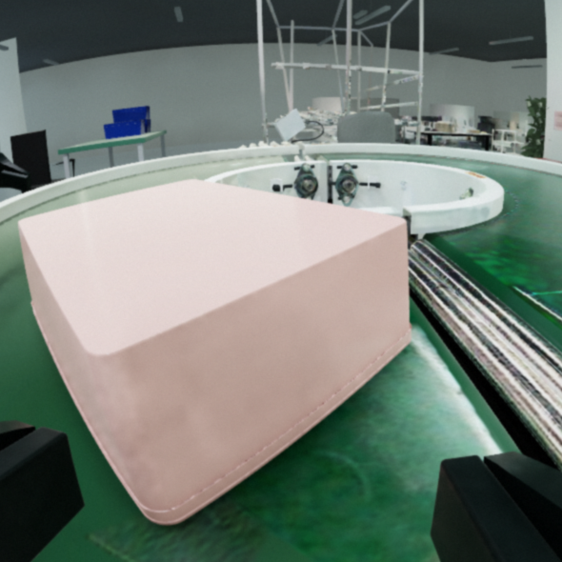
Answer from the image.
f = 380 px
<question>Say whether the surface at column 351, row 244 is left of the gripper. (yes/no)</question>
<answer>no</answer>
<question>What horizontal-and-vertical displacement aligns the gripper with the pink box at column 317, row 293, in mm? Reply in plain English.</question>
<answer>Just 12 millimetres to the right and 25 millimetres up.</answer>
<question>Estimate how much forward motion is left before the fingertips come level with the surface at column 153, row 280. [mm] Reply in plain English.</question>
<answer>Approx. 105 millimetres.</answer>
